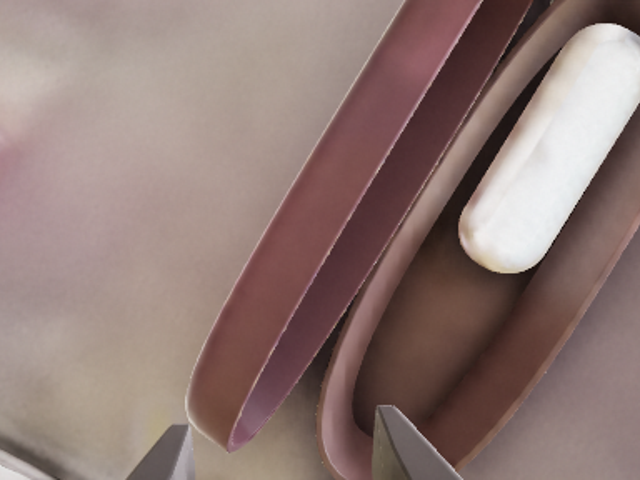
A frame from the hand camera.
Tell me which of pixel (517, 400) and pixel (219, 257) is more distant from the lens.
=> That's pixel (219, 257).
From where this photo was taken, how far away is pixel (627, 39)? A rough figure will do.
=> Roughly 18 cm from the viewpoint.
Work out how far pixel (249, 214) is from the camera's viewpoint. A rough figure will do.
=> The depth is 21 cm.
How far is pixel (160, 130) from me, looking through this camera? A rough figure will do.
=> 21 cm.
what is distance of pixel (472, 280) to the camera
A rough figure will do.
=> The camera is 20 cm from pixel (472, 280).
